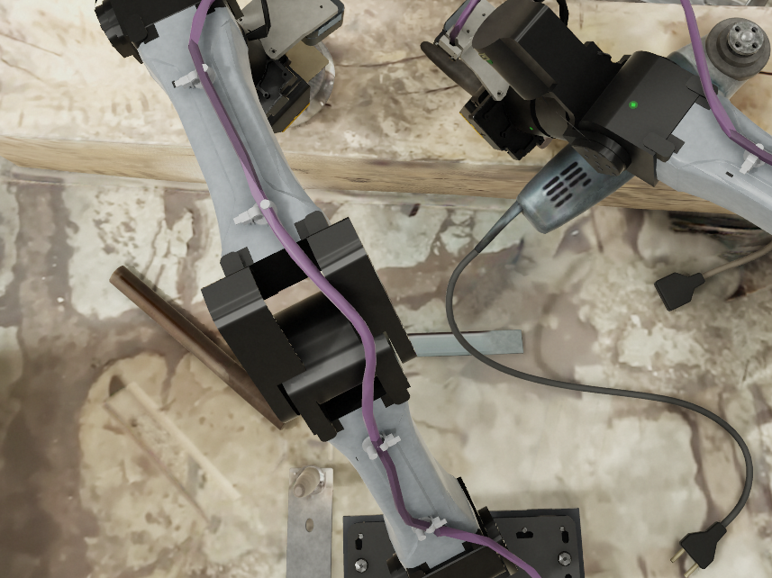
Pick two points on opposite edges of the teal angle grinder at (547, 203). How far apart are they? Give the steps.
True size ~ 4.9 cm
Edges: (530, 180), (563, 224)
Apparent size = sqrt((563 - 530)**2 + (224 - 180)**2) = 55 px
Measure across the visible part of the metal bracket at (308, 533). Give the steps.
True size ~ 4.5 cm
Edges: (287, 533), (332, 534)
Apparent size = sqrt((332 - 287)**2 + (534 - 533)**2) = 45 px
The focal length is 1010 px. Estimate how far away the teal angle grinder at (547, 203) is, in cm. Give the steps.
Distance = focal length * true size / apparent size = 1010 * 4.9 / 55 = 90.0 cm
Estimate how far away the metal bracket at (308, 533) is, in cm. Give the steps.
Distance = focal length * true size / apparent size = 1010 * 4.5 / 45 = 101.0 cm
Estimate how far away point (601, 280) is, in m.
1.073
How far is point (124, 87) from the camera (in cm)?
101.2
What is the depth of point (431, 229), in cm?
110.0
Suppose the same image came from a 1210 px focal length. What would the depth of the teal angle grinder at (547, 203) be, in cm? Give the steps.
Distance = focal length * true size / apparent size = 1210 * 4.9 / 55 = 107.8 cm
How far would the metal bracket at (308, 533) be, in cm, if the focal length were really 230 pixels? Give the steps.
Distance = focal length * true size / apparent size = 230 * 4.5 / 45 = 23.0 cm
